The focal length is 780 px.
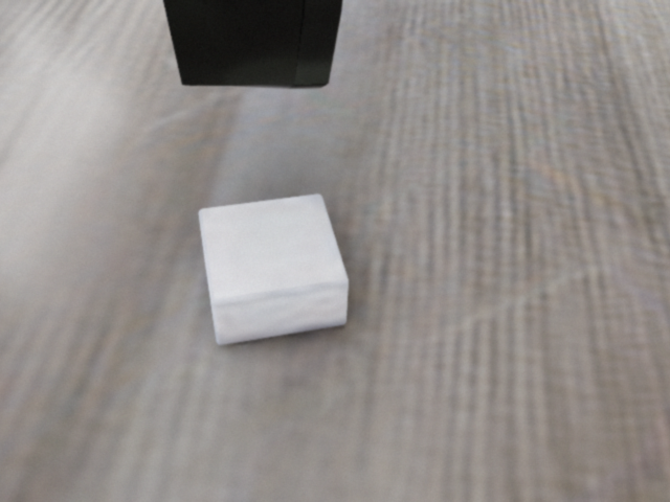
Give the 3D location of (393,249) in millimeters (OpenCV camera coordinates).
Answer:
(15, 0, 196)

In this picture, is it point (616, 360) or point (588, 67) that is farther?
point (588, 67)

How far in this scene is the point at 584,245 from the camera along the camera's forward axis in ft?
0.653

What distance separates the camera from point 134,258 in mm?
192

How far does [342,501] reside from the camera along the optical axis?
0.485ft

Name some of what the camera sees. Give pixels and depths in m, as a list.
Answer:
- small white block [300,282]: 0.166 m

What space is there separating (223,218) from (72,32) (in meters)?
0.127

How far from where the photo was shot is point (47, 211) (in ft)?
0.667

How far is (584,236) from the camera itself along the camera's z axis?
20.1 centimetres

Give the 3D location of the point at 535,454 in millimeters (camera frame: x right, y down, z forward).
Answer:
(40, 41, 156)

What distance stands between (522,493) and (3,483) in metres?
0.099

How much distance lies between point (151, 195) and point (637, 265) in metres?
0.128

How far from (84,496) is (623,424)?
109 millimetres

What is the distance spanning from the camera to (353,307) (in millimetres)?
182

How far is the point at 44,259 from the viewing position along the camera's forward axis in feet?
0.627

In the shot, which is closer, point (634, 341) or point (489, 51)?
point (634, 341)

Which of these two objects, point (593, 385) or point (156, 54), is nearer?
point (593, 385)

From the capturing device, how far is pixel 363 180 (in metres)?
0.215
